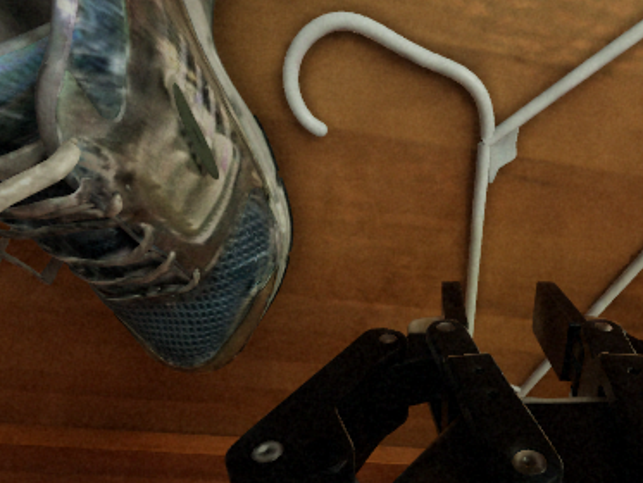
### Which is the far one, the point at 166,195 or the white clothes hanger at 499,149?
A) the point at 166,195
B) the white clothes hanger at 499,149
B

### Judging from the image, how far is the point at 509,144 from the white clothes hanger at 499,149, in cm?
0.6 centimeters.

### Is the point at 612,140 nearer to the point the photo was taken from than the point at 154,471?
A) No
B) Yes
B

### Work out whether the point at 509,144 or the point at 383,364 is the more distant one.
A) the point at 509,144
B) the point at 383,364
A

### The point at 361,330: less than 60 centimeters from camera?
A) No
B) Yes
B

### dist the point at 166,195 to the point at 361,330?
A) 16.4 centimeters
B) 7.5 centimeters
A

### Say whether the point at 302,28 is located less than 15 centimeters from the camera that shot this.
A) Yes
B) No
B

